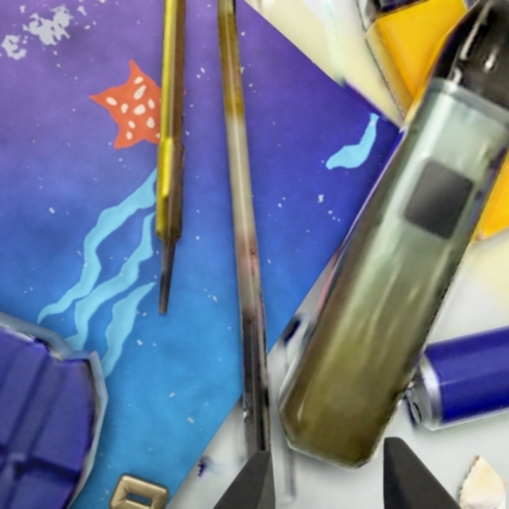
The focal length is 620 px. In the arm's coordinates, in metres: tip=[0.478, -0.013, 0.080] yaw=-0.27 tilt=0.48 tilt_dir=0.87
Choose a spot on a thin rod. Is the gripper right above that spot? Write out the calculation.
Thin rod: at (227, 60)
Spot straight below the gripper: (299, 430)
Error right in the image: about -0.012 m
Error up in the image: about 0.086 m
Image right, in the arm's axes = (cos(yaw), sin(yaw)) = (cos(-0.27), sin(-0.27)) = (0.964, -0.267)
Image up, in the arm's axes = (-sin(yaw), cos(yaw)) = (0.267, 0.964)
Move = error right * image right + error up * image up = -0.012 * (0.964, -0.267) + 0.086 * (0.267, 0.964) = (0.011, 0.086) m
Target = tip + move = (0.478, -0.013) + (0.011, 0.086) = (0.489, 0.073) m
Length of the move = sqrt(0.011^2 + 0.086^2) = 0.087 m
Lined up (within 0.02 m)? 0.087 >= 0.02, so no
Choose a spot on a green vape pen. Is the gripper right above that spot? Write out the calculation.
Green vape pen: at (378, 269)
Spot straight below the gripper: (299, 430)
Error right in the image: about 0.019 m
Error up in the image: about 0.035 m
Image right, in the arm's axes = (cos(yaw), sin(yaw)) = (cos(-0.27), sin(-0.27)) = (0.964, -0.267)
Image up, in the arm's axes = (-sin(yaw), cos(yaw)) = (0.267, 0.964)
Move = error right * image right + error up * image up = 0.019 * (0.964, -0.267) + 0.035 * (0.267, 0.964) = (0.028, 0.029) m
Target = tip + move = (0.478, -0.013) + (0.028, 0.029) = (0.506, 0.016) m
Length of the move = sqrt(0.028^2 + 0.029^2) = 0.040 m
Lined up (within 0.02 m)? 0.040 >= 0.02, so no
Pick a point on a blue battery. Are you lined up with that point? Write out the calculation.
Blue battery: at (506, 375)
Spot straight below the gripper: (299, 430)
Error right in the image: about 0.050 m
Error up in the image: about 0.009 m
Image right, in the arm's axes = (cos(yaw), sin(yaw)) = (cos(-0.27), sin(-0.27)) = (0.964, -0.267)
Image up, in the arm's axes = (-sin(yaw), cos(yaw)) = (0.267, 0.964)
Move = error right * image right + error up * image up = 0.050 * (0.964, -0.267) + 0.009 * (0.267, 0.964) = (0.051, -0.005) m
Target = tip + move = (0.478, -0.013) + (0.051, -0.005) = (0.529, -0.018) m
Length of the move = sqrt(0.051^2 + (-0.005)^2) = 0.051 m
Lined up (within 0.02 m)? 0.051 >= 0.02, so no
